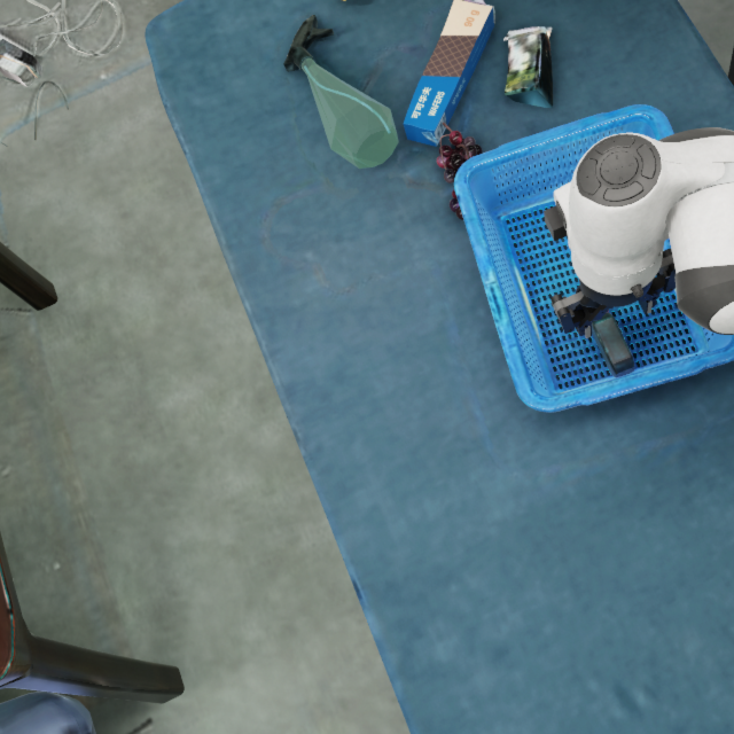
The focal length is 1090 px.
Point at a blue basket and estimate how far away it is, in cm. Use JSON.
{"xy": [506, 270], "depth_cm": 138.8}
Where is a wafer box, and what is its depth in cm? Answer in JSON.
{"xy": [453, 48], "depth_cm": 149.2}
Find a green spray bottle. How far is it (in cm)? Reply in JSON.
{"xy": [358, 117], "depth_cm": 144.4}
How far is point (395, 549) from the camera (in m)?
1.328
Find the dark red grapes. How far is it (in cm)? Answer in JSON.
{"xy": [465, 151], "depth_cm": 144.4}
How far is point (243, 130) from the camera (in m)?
1.581
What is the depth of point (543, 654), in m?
1.248
